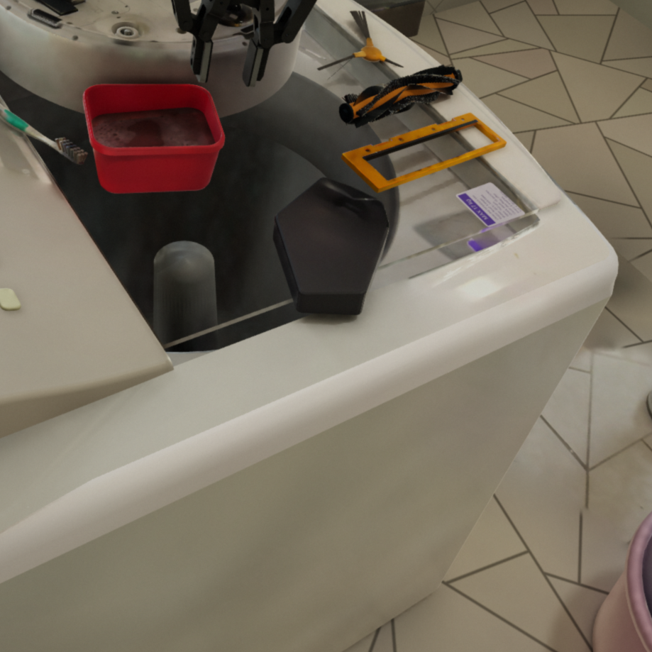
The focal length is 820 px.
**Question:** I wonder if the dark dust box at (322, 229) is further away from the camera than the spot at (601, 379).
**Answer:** nope

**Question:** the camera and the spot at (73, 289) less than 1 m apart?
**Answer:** yep

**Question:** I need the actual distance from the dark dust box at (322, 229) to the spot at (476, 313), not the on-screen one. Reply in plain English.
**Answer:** Around 0.158 m.

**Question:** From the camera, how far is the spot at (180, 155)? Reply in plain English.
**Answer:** It's roughly 0.717 m from the lens.

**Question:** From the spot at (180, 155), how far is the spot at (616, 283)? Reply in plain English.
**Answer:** It comes to 1.611 m.

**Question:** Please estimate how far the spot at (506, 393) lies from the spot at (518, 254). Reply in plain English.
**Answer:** Somewhere around 0.173 m.

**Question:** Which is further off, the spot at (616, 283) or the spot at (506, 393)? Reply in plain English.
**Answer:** The spot at (616, 283) is the farther one.

